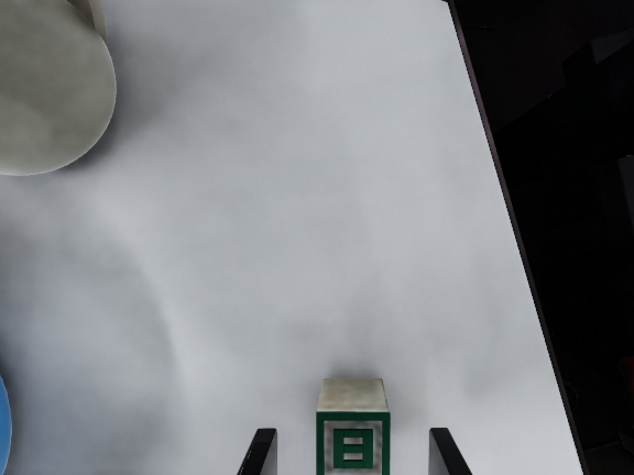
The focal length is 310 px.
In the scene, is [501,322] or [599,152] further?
[599,152]

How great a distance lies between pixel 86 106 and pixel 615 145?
388 mm

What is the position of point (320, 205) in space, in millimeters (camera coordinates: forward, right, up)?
(145, 3, 15)

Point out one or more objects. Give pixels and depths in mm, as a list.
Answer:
- letter cube block (356, 428): 118 mm

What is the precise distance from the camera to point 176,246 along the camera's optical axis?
15.3 centimetres

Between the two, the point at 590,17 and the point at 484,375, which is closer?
the point at 484,375

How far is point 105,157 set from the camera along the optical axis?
15.5 centimetres

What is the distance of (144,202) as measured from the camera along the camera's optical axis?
15.4 centimetres

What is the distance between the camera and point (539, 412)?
136 mm

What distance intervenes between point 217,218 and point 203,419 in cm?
9.5

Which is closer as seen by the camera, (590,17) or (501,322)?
(501,322)

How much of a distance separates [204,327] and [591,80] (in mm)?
383

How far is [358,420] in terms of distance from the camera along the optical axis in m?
0.117

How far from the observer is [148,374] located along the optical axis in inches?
6.16

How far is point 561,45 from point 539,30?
0.253ft

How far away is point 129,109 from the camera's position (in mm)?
154

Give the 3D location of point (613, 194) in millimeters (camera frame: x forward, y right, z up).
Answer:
(649, 679, 99)

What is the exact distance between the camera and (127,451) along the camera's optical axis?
0.159 metres
